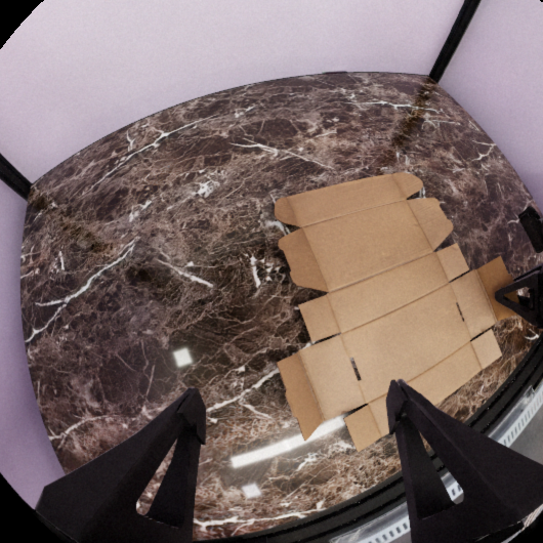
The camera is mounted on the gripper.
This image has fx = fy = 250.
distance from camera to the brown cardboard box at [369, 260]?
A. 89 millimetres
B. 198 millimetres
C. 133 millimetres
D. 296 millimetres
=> D. 296 millimetres
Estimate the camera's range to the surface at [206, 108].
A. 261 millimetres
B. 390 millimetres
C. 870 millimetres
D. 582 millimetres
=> B. 390 millimetres
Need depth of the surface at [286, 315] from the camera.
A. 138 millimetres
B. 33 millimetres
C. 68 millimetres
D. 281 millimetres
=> D. 281 millimetres
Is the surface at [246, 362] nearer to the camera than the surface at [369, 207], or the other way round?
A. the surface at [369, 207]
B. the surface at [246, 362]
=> B. the surface at [246, 362]
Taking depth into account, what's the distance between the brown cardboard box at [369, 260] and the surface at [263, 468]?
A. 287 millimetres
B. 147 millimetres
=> A. 287 millimetres
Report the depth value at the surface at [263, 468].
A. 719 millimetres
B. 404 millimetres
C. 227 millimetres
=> C. 227 millimetres
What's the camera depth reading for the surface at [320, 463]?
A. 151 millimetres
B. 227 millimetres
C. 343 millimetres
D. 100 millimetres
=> B. 227 millimetres
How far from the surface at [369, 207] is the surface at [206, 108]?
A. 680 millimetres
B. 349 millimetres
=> B. 349 millimetres
